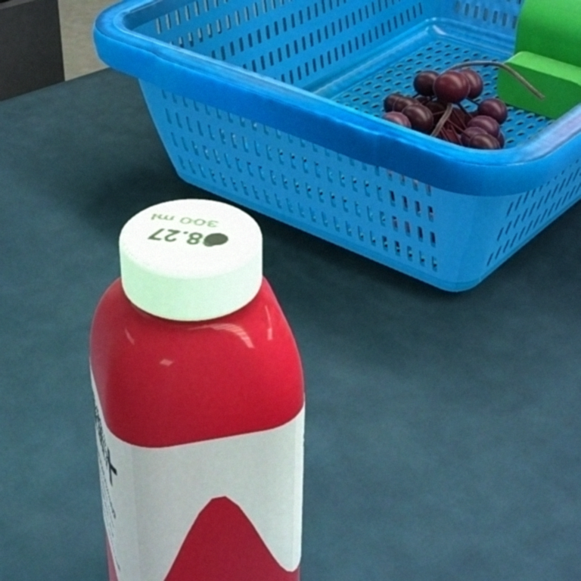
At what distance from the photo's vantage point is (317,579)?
0.515 m

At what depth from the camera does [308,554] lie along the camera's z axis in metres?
0.526

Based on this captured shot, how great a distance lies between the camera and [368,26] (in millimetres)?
877

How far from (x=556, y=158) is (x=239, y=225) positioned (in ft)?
0.813

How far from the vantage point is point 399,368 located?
625mm

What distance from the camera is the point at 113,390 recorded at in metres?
0.380

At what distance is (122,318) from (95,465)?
0.650ft

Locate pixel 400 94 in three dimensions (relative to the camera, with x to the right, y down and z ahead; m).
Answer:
(0.066, -0.116, 0.799)

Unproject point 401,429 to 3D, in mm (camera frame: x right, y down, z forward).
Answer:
(49, 61, 589)

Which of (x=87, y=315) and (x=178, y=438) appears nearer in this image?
(x=178, y=438)

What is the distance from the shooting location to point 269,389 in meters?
0.382

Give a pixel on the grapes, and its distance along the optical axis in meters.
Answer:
(474,125), 0.779 meters

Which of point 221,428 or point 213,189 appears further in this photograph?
point 213,189

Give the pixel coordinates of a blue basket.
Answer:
[466,228]

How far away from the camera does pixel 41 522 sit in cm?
53.9

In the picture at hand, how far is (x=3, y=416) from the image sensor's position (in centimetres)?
59.3

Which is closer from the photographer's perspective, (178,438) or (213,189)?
(178,438)

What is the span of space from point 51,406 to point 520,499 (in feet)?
0.687

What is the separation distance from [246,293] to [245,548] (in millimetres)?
86
